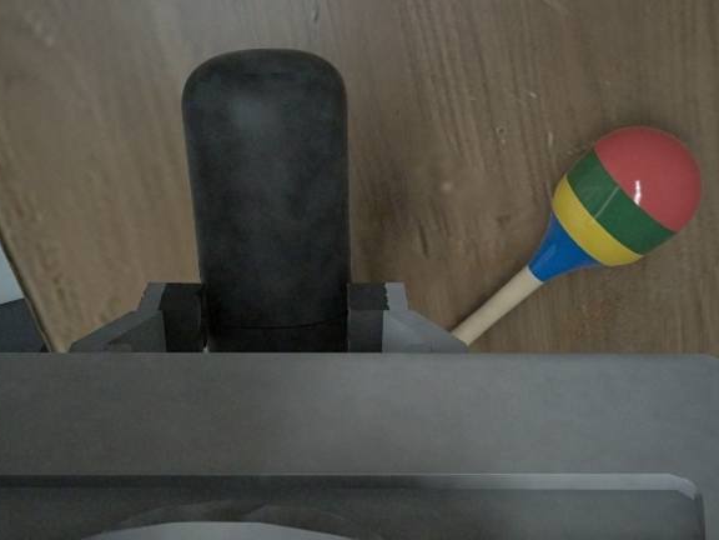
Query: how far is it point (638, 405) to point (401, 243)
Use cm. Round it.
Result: 28 cm
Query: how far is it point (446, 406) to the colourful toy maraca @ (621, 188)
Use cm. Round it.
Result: 25 cm
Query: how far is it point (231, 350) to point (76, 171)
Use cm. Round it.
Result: 23 cm
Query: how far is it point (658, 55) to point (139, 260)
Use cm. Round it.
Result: 28 cm
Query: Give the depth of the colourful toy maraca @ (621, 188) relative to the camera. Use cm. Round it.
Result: 37 cm
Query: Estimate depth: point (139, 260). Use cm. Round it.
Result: 43 cm
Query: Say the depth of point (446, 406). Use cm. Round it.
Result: 15 cm
